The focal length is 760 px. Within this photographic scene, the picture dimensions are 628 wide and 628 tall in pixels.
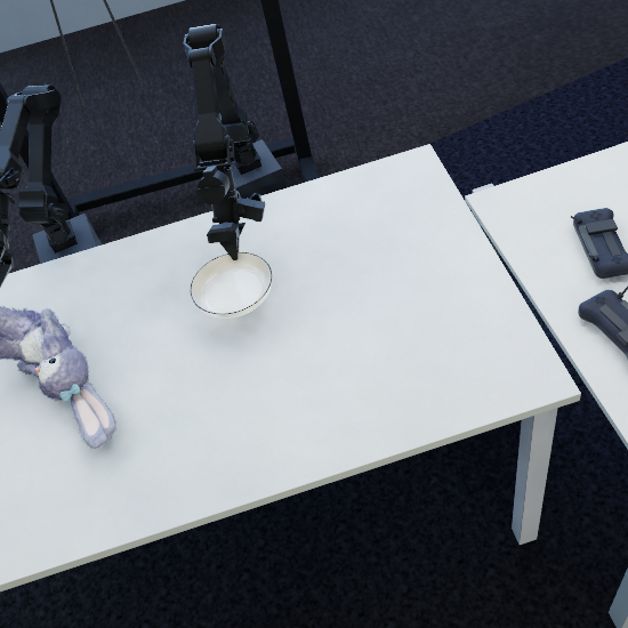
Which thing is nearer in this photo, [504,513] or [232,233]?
[232,233]

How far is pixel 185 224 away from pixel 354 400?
2.207 ft

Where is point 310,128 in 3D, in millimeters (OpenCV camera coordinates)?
(-17, -789, 3200)

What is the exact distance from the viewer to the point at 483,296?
5.131 ft

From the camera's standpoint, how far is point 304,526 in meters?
2.11

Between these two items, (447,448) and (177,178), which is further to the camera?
(177,178)

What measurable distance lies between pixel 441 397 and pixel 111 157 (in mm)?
2342

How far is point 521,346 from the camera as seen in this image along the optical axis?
147.4cm

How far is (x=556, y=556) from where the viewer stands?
195.1 centimetres

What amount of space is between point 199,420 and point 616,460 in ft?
4.02

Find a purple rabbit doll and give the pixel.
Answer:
(6, 338)

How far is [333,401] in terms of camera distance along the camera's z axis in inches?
57.79

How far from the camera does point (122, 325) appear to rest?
5.505 feet

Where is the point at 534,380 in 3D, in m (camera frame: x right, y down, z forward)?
(0.416, 0.126, 1.422)

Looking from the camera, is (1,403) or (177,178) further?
(177,178)

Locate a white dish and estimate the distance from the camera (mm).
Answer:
(232,290), 1632 mm

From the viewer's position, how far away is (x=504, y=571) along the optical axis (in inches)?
76.79

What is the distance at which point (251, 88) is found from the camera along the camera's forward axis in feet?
11.31

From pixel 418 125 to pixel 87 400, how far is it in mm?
2044
